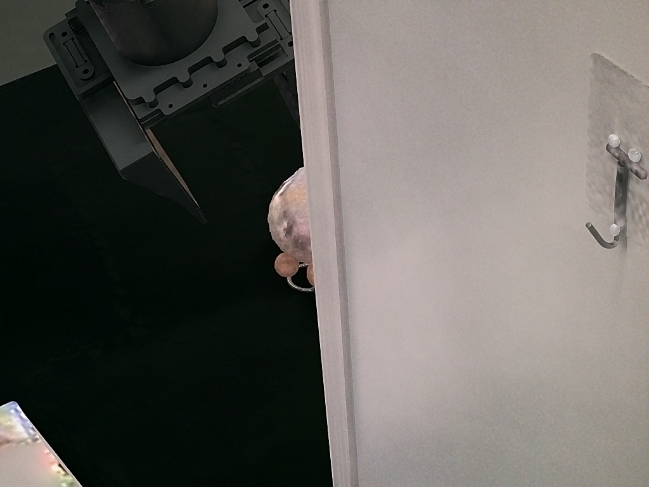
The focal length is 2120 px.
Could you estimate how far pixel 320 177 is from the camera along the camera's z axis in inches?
34.09

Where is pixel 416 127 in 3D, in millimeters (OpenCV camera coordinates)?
(34, -43, 787)

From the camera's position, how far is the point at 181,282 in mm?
1247

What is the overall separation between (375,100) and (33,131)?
616mm

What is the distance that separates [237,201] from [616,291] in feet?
2.022

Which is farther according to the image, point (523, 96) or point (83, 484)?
point (83, 484)

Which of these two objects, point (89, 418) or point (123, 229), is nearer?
point (89, 418)

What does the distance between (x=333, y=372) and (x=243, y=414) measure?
22.6cm

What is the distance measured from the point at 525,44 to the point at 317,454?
0.463 metres

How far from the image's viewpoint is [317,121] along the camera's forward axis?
0.848 meters

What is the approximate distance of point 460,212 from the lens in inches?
30.84

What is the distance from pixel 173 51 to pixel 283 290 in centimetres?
22.1

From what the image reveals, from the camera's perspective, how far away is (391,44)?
778 mm

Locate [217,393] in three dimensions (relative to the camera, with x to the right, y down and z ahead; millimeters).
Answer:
(-59, 83, 1166)

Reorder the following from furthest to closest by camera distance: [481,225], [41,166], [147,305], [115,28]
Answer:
[41,166] → [147,305] → [115,28] → [481,225]

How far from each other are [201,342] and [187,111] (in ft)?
0.782

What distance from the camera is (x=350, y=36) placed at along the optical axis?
2.635 feet

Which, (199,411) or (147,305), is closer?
(199,411)

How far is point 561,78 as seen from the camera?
0.689 meters

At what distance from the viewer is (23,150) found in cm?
136.8

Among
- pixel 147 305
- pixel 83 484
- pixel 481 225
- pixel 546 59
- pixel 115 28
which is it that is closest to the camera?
pixel 546 59

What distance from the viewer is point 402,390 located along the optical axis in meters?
0.887

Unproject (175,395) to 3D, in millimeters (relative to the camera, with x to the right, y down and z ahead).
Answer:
(-82, 84, 1167)
